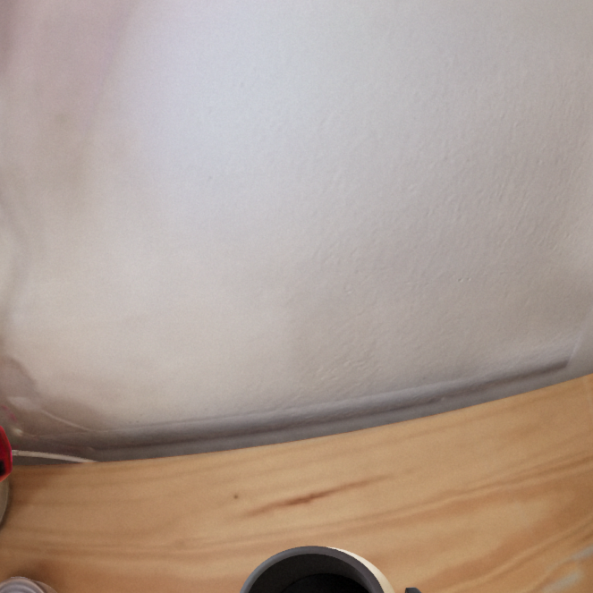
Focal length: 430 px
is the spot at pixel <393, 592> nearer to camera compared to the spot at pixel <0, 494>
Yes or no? Yes
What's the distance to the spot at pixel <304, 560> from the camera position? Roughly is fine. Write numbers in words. Nine centimetres
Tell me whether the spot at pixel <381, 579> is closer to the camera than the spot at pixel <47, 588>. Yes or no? Yes
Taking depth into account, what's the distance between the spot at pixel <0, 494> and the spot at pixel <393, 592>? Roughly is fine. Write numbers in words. Thirty-two centimetres
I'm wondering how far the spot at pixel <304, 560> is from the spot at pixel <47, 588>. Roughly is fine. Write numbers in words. Twenty-four centimetres
